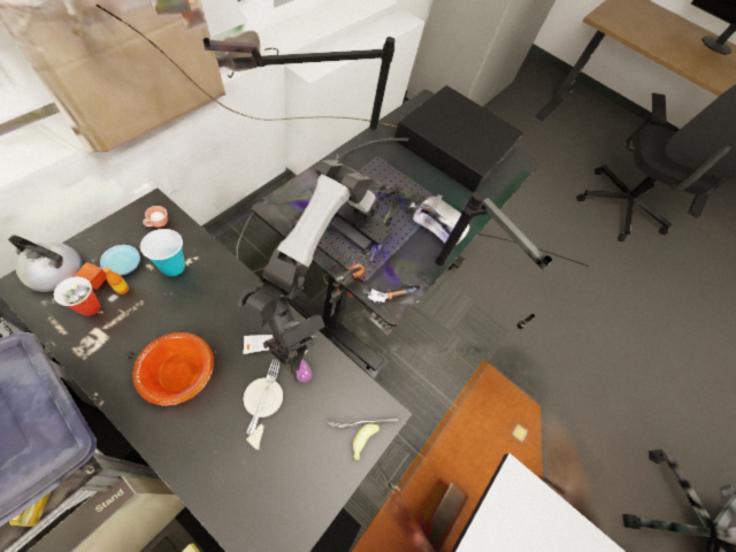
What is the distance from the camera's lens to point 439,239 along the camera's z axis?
1.313 m

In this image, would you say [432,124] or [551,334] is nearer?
[432,124]

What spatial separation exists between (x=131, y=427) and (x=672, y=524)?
2056 mm

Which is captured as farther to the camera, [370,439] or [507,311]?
[507,311]

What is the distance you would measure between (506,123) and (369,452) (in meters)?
1.323

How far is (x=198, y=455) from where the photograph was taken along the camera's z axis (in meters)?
0.896

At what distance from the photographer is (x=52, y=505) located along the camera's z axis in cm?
74.8

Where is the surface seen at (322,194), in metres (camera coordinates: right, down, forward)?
(-0.092, -0.164, 0.781)

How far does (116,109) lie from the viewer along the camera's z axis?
1.231 metres

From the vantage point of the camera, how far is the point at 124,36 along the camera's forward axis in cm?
115.0

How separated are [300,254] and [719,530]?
6.733 ft

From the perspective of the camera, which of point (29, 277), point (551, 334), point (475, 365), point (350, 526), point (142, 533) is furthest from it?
point (551, 334)

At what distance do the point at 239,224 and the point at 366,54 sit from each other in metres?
1.178

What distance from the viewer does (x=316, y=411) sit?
98.8 cm

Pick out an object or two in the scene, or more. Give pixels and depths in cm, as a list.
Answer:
- yellow banana toy (358, 442): 94.3 cm
- black box (451, 133): 146.3 cm
- red cup (89, 300): 95.5 cm
- blue cup (168, 261): 102.0 cm
- orange handled wrench (376, 299): 114.9 cm
- red bowl (160, 383): 95.7 cm

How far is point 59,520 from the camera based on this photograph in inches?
53.77

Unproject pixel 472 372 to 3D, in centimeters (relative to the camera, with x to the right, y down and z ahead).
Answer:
(51.3, 47.3, 190.4)

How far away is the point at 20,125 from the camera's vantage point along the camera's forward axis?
1260 mm
